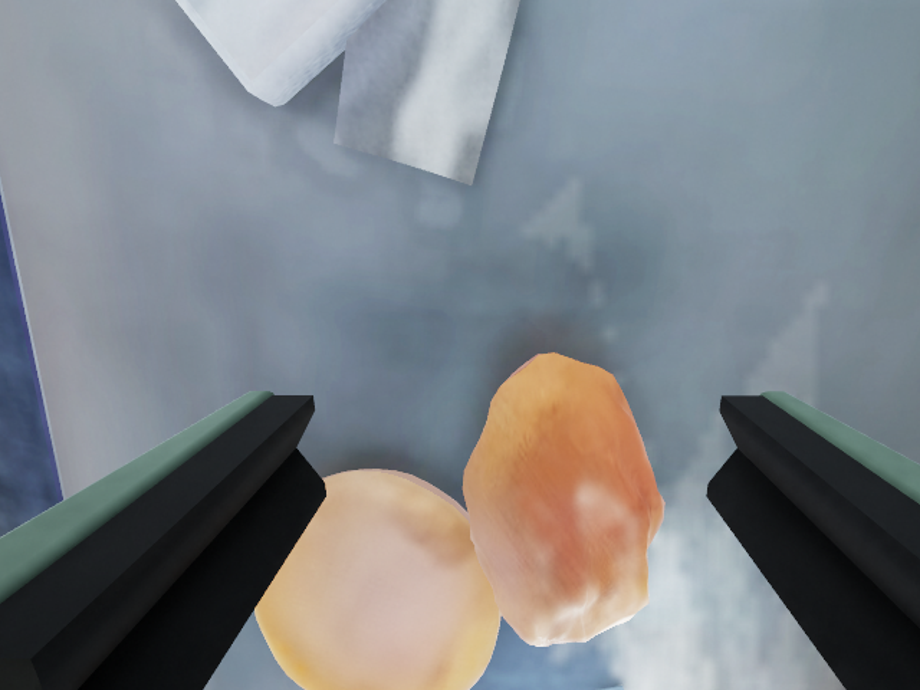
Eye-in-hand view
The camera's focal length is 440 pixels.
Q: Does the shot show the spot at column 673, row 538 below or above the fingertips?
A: below
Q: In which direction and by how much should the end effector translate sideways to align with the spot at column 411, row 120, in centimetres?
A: left 2.7 cm
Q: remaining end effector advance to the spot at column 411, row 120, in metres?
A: 0.042 m
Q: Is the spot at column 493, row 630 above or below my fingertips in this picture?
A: below
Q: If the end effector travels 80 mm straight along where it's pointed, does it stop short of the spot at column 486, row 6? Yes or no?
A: no
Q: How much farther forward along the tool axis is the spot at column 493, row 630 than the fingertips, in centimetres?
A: 3.0 cm
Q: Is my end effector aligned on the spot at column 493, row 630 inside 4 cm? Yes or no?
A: no
